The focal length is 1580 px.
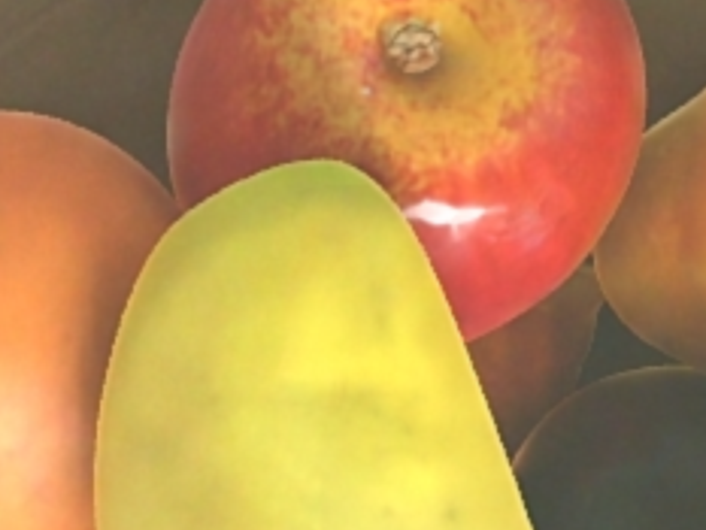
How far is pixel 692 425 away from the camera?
0.887 ft

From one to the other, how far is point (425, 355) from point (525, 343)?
0.096m

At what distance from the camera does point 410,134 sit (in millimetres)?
229

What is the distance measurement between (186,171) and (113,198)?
16 mm

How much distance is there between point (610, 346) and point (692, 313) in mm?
54

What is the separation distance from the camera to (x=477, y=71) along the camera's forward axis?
232 mm

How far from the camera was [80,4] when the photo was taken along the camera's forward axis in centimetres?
28.3

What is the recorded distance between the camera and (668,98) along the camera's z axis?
1.006 feet

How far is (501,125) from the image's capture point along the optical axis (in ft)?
0.754

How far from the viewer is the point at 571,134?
235mm

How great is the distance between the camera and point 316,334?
19.8 centimetres

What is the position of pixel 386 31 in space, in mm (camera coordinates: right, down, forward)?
(5, -34, 235)

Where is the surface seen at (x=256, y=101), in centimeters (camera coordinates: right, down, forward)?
(-1.4, -2.4, 23.2)

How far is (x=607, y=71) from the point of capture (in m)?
0.239

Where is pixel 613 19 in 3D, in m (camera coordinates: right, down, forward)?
(0.038, -0.037, 0.244)
